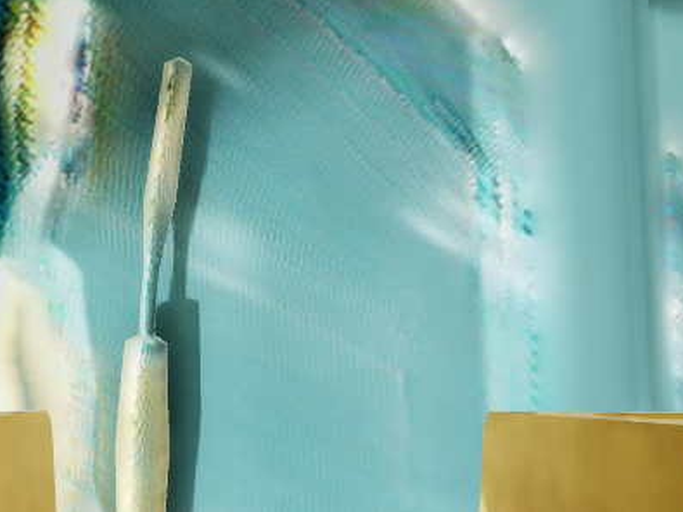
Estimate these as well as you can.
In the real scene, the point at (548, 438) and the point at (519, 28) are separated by 5.5 in, point to point.
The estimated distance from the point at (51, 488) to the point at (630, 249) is 5.2 in.
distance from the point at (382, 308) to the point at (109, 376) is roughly 2.0 in
